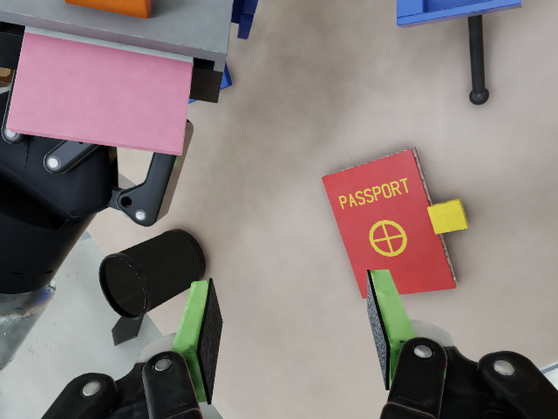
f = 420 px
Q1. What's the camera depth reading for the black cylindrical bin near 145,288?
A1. 44.5 cm

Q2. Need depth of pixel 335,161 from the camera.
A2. 39.7 cm

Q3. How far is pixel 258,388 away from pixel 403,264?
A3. 28.1 cm

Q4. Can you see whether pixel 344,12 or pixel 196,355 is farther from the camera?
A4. pixel 344,12

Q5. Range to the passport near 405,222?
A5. 36.2 cm

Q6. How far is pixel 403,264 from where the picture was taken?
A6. 37.4 cm

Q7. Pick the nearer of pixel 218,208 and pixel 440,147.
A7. pixel 440,147

